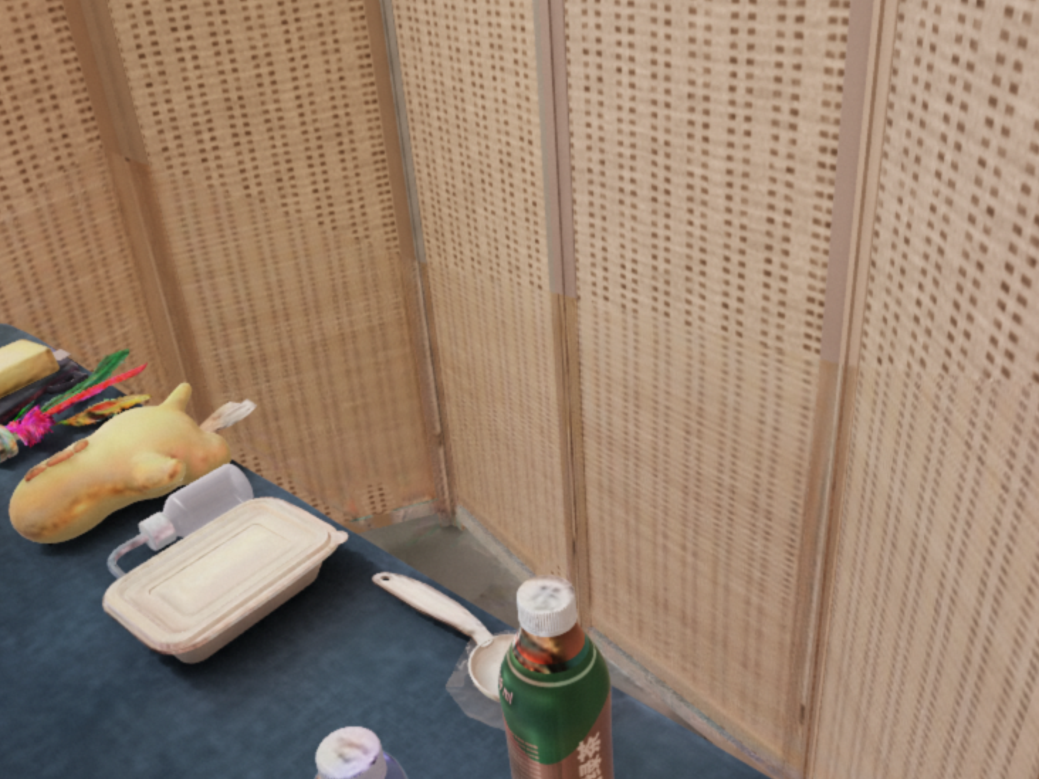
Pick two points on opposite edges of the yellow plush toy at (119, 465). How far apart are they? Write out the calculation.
True span ≈ 27.8 cm
Edge pixels: (11, 520), (249, 401)
Span in pixels = sqrt((249 - 11)^2 + (520 - 401)^2) = 266 px
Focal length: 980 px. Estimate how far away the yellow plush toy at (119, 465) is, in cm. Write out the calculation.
Distance from the camera = focal length * true span / span in pixels = 980 * 27.8 / 266 = 102.4 cm
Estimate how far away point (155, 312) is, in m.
1.73
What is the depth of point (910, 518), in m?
0.92
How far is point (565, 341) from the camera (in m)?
1.45
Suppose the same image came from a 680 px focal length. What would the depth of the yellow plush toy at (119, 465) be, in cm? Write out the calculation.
Distance from the camera = focal length * true span / span in pixels = 680 * 27.8 / 266 = 71.1 cm
